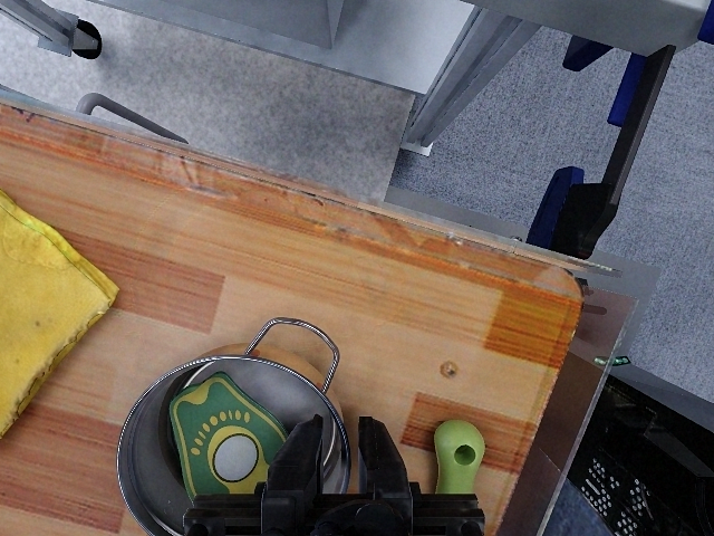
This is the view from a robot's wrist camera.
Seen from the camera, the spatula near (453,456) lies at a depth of 164mm.
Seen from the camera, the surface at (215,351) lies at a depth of 162mm.
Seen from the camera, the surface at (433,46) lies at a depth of 479mm.
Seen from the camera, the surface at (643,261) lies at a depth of 713mm.
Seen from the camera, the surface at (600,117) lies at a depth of 679mm.
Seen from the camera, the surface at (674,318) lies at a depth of 728mm.
